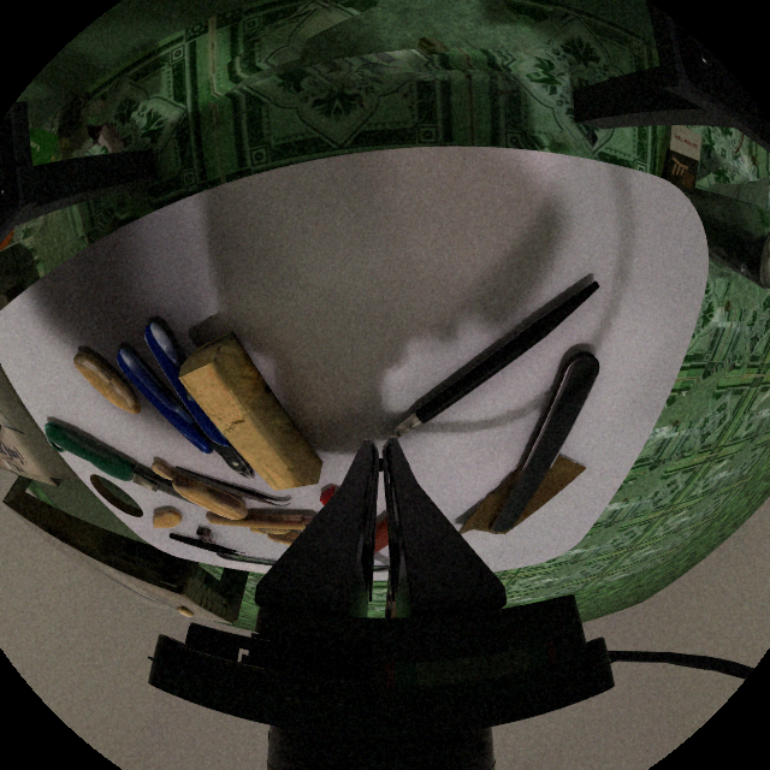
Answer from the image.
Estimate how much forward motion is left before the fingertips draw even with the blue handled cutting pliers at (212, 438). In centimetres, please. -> 3.2
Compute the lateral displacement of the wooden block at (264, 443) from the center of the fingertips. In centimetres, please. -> 5.9 left
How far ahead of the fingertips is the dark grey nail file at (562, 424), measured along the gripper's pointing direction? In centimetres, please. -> 2.8
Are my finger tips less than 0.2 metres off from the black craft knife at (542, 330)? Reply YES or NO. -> YES
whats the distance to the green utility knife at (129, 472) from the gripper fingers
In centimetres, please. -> 23.4
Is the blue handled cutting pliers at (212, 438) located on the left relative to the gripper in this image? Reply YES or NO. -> YES
